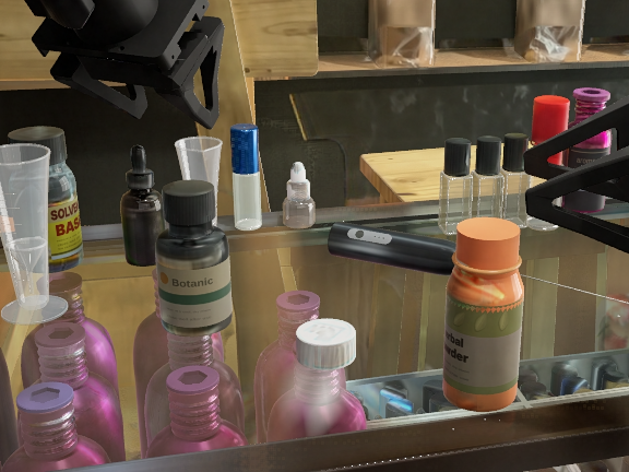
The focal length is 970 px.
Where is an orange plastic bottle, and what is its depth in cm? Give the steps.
Position in the image: (485, 287)
Edge pixels: (480, 411), (487, 217)
Size in pixels = sqrt((487 - 480)**2 + (411 - 217)**2) = 194 px
True size ~ 12.3 cm
Depth = focal length * true size / size in pixels = 970 * 12.3 / 194 = 61.5 cm
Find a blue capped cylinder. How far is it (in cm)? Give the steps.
Position in the image: (246, 216)
Edge pixels: (246, 175), (248, 230)
Size in pixels = sqrt((248 - 246)**2 + (230 - 175)**2) = 55 px
True size ~ 5.3 cm
Depth = focal length * true size / size in pixels = 970 * 5.3 / 55 = 93.5 cm
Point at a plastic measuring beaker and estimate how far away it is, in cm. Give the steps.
Position in the image: (22, 184)
Edge pixels: (32, 144), (34, 324)
Size in pixels = sqrt((34 - 32)**2 + (324 - 144)**2) = 180 px
True size ~ 13.2 cm
Depth = focal length * true size / size in pixels = 970 * 13.2 / 180 = 71.1 cm
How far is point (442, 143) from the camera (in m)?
1.93
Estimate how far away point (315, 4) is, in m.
0.97
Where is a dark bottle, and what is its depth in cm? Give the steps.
Position in the image: (197, 276)
Edge pixels: (190, 226), (196, 336)
Size in pixels = sqrt((196 - 190)**2 + (336 - 226)**2) = 110 px
True size ~ 8.1 cm
Depth = focal length * true size / size in pixels = 970 * 8.1 / 110 = 71.4 cm
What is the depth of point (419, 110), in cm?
189.5
